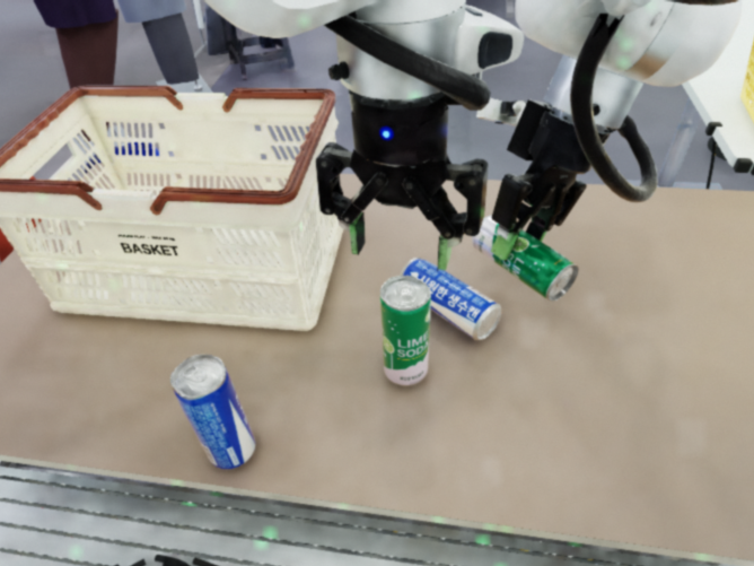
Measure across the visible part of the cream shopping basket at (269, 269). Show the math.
Physical span ≈ 32.5 cm
Opposite edges: (152, 319), (156, 86)
Span in pixels = √((156 - 152)² + (319 - 86)²) = 233 px
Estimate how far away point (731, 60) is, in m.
1.181
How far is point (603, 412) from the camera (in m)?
0.597
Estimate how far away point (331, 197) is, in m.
0.479
